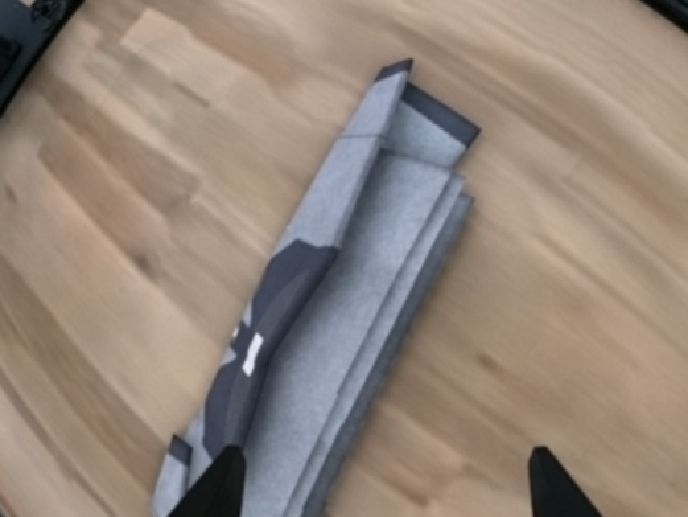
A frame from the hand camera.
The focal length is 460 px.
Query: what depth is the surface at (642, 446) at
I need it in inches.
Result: 9.3in
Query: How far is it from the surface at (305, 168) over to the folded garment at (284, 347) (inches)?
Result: 4.8in
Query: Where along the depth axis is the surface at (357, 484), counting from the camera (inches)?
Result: 10.6in
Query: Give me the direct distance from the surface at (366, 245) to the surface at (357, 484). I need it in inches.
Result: 6.0in
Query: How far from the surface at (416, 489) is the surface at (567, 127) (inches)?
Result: 10.3in
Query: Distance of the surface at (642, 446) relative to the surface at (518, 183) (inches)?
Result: 7.7in
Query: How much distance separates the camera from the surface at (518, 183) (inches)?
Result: 11.0in
